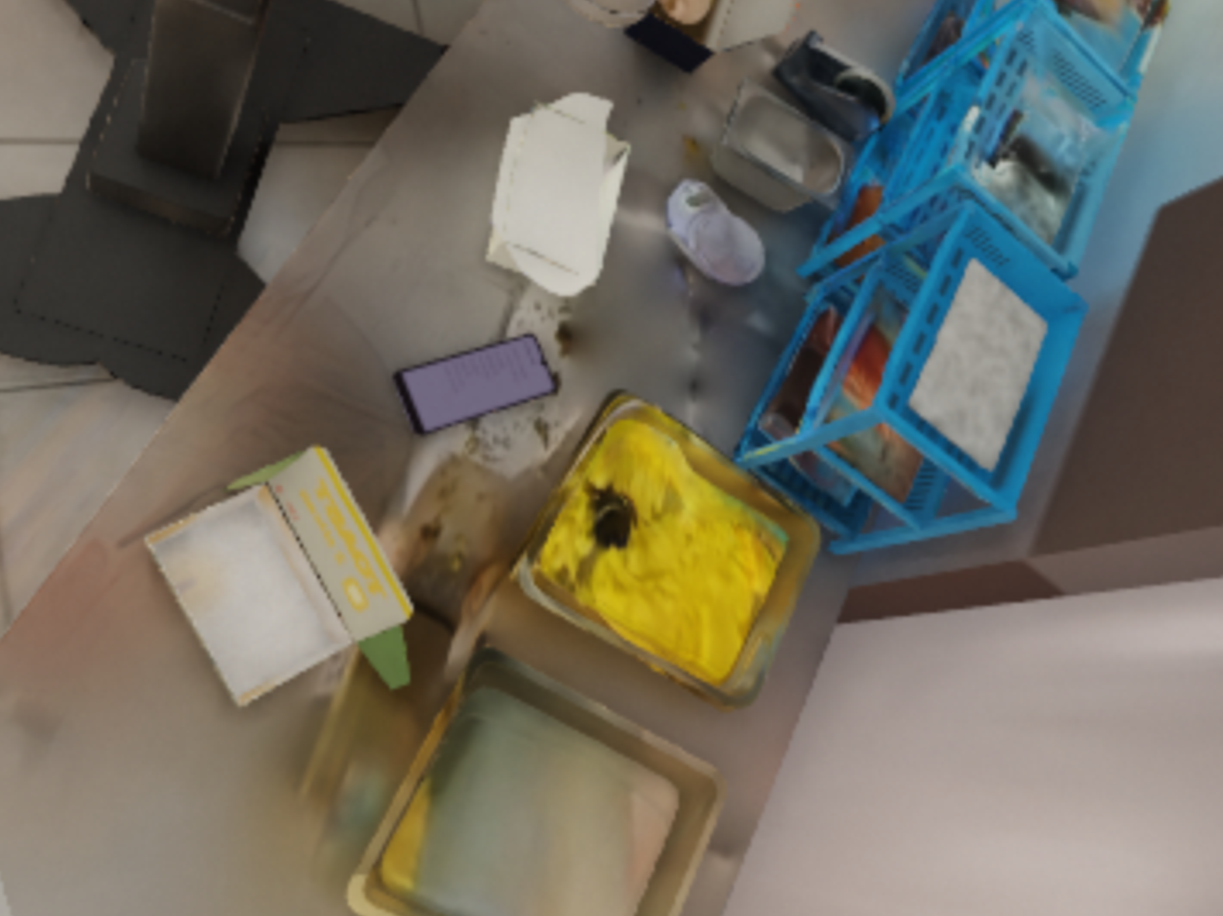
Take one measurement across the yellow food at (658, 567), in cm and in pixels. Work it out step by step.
Real size ~ 19.4 cm
Edges: (623, 625), (709, 483)
Apparent size = sqrt((709 - 623)**2 + (625 - 483)**2) = 166 px
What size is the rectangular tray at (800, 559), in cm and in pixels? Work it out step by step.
Real size ~ 30.4 cm
Edges: (561, 487), (791, 610)
Apparent size = sqrt((791 - 561)**2 + (610 - 487)**2) = 261 px
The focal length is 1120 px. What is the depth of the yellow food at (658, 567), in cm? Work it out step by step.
Depth = focal length * real size / apparent size = 1120 * 19.4 / 166 = 130.9 cm
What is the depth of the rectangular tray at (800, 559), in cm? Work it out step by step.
Depth = focal length * real size / apparent size = 1120 * 30.4 / 261 = 130.5 cm
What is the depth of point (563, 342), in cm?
128.9
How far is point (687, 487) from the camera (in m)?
1.29
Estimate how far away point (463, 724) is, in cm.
110.9
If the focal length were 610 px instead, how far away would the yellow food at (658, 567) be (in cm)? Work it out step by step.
Depth = focal length * real size / apparent size = 610 * 19.4 / 166 = 71.3 cm
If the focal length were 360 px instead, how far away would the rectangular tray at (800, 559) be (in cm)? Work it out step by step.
Depth = focal length * real size / apparent size = 360 * 30.4 / 261 = 41.9 cm
